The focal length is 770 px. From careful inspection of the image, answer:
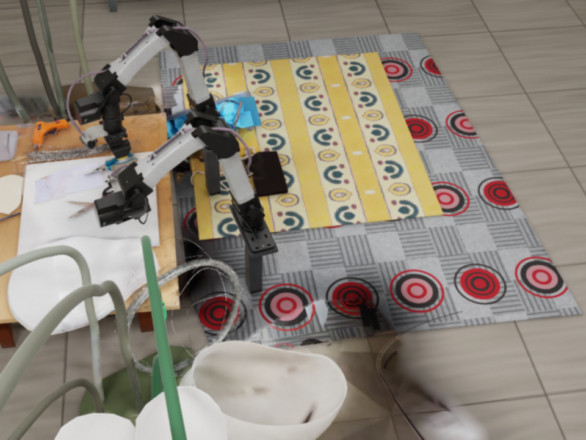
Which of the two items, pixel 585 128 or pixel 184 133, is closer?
pixel 184 133

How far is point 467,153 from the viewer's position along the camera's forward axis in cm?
293.0

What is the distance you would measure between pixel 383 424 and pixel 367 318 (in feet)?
1.167

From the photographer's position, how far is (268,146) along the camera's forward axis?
2921 millimetres

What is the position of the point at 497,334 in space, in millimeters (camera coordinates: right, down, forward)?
(623, 349, 2368)

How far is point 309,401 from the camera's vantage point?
199.8 centimetres

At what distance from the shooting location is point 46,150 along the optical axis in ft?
8.096

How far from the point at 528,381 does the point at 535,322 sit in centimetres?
21.9

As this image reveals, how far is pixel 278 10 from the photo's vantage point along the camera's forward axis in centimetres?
360.3

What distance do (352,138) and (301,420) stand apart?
129.7cm

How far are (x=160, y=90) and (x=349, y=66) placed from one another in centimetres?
79.9

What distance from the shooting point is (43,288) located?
6.794 ft

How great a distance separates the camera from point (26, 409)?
216.0 cm

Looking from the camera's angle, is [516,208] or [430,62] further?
[430,62]

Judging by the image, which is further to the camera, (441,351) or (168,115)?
(168,115)

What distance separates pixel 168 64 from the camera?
3282 millimetres

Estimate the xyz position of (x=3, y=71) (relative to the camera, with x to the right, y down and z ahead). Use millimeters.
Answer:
(-961, -493, 2564)
